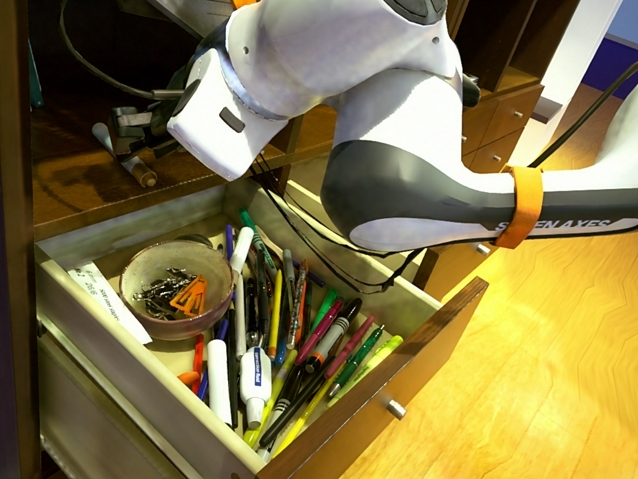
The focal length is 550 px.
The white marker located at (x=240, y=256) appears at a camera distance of 25.5 inches.
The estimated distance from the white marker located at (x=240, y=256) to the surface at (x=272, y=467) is 12.9 inches.
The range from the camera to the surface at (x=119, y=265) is 24.9 inches.
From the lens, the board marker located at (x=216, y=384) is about 19.4 inches away.
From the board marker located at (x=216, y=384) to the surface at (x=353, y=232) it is 8.2 inches.
